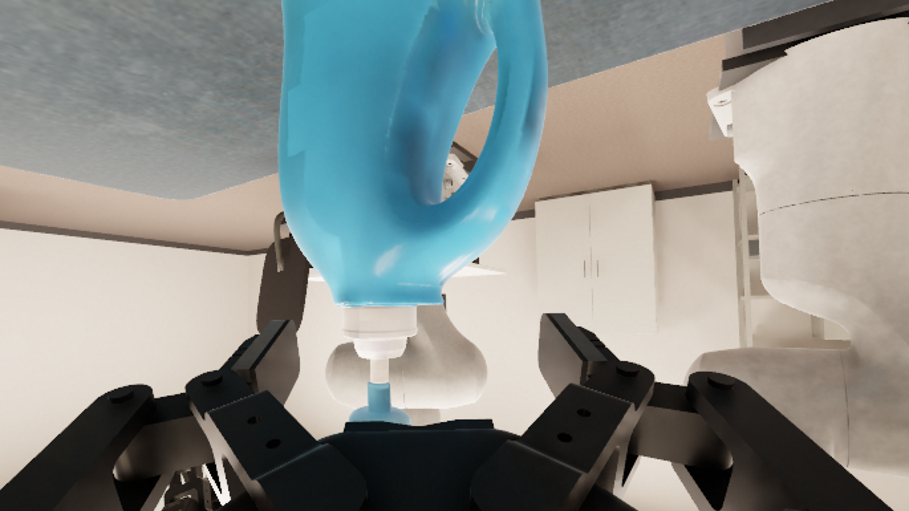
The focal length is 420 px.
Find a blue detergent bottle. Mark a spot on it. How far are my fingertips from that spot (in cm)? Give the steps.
Where the fingertips would meet: pixel (417, 334), depth ~ 15.3 cm
Blue detergent bottle: pixel (362, 0), depth ~ 18.1 cm
Ahead = object depth - fingertip depth = 18.1 - 15.3 = 2.8 cm
Right of the fingertips ~ -2.3 cm
Down from the fingertips ~ -14.2 cm
Distance = sqrt(ahead**2 + right**2 + down**2) = sqrt(2.8**2 + (-2.3)**2 + (-14.2)**2) = 14.7 cm
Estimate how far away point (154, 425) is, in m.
0.095
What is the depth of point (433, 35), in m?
0.177
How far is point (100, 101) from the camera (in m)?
0.461
